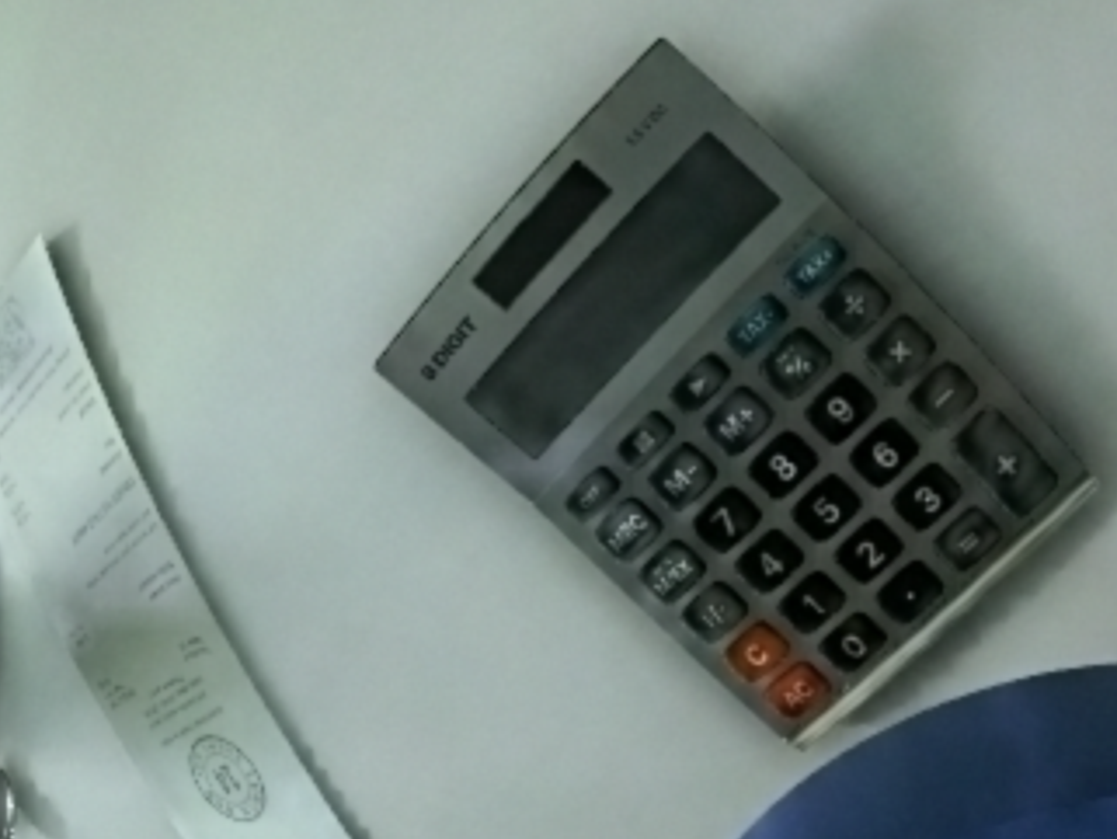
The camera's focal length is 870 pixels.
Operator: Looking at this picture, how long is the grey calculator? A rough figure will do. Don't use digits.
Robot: fourteen centimetres
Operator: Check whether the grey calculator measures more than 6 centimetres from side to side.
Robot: yes
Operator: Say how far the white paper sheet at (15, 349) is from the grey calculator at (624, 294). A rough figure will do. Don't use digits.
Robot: twenty-three centimetres
